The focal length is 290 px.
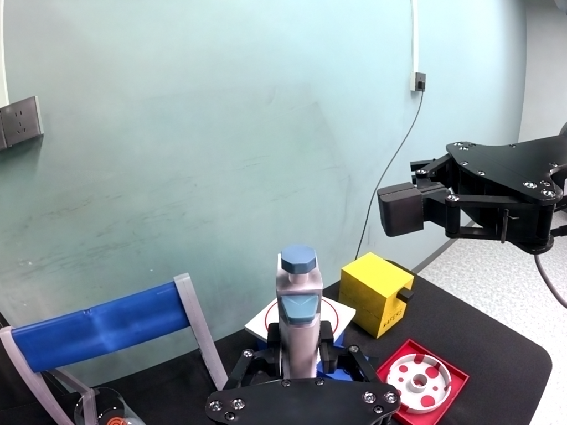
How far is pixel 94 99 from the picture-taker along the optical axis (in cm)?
50.4

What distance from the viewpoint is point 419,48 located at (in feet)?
3.458

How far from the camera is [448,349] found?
496 mm

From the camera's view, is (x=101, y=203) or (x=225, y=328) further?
(x=225, y=328)

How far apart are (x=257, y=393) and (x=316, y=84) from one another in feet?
2.847

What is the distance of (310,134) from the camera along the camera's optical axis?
2.910ft

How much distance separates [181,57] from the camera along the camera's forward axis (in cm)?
58.2

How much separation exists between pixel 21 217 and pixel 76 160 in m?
0.203

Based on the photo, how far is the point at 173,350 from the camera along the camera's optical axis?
87.6 cm

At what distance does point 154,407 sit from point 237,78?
773mm

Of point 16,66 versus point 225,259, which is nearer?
point 16,66

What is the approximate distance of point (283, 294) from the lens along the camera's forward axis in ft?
0.470

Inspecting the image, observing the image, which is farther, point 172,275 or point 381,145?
point 381,145

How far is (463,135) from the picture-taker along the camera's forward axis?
159.6 cm

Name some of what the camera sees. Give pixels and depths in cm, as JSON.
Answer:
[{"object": "yellow box", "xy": [363, 283], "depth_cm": 54.8}, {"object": "stained liner", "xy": [415, 394], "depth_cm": 41.0}]

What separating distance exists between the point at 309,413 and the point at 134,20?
72.9 centimetres

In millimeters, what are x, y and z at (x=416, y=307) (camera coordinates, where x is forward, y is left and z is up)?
(625, -325, -234)

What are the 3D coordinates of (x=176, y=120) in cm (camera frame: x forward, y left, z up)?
(63.7, 25.9, 22.3)
